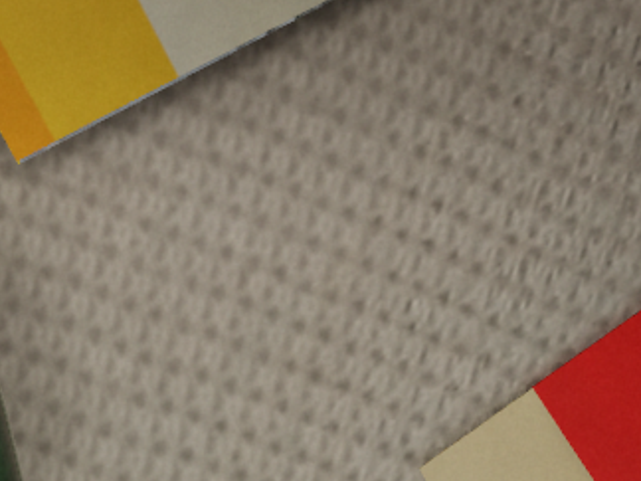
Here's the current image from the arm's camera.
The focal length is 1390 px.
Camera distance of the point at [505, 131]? 38.1 cm.
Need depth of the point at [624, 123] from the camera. 38.5 cm.
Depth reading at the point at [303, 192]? 37.7 cm.
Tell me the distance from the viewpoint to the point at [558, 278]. 38.9 cm.
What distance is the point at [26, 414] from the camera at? 37.7 cm.
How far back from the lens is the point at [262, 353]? 38.2 cm.
